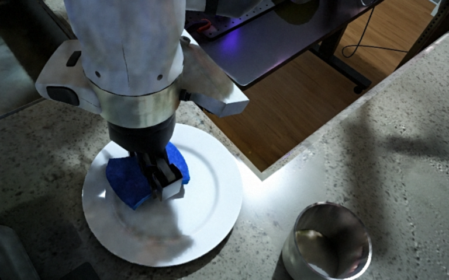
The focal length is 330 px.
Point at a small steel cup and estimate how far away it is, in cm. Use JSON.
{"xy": [346, 245], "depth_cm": 43.9}
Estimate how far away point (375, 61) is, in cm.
207.7
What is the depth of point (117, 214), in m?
0.45
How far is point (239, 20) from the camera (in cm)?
84.8
